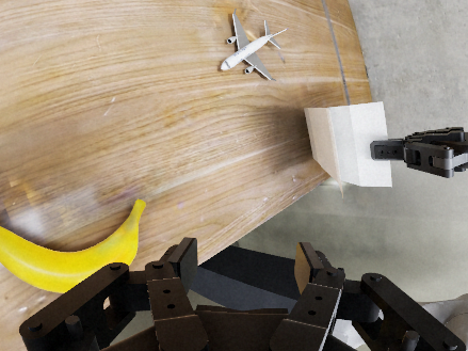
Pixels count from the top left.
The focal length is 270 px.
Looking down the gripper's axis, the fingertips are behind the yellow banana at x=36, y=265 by 17mm.
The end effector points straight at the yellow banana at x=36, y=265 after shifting 181mm left and 27mm down.
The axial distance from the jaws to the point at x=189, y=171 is 187mm.
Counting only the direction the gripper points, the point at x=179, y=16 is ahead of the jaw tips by 198mm.
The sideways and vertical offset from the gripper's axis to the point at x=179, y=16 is 95mm left and 241mm up.
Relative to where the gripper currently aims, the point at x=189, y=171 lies 76mm left and 30mm up.
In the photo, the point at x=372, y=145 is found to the right of the gripper.
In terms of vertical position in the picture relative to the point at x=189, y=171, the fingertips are further down.
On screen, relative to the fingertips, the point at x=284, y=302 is lower.
